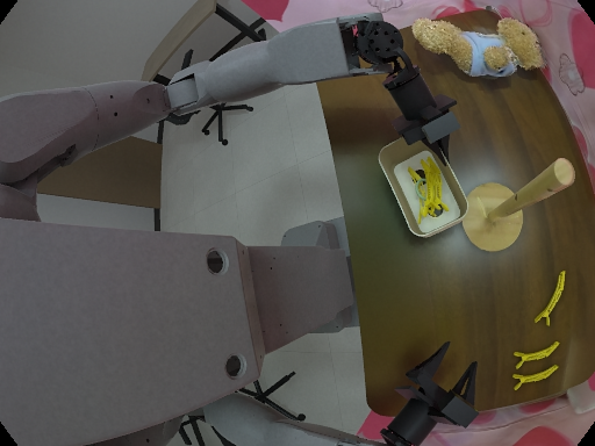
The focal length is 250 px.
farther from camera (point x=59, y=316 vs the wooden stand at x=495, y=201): the wooden stand at x=495, y=201
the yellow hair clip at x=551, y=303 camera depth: 276mm
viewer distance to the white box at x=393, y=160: 459mm
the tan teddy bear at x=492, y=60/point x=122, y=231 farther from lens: the tan teddy bear at x=492, y=60
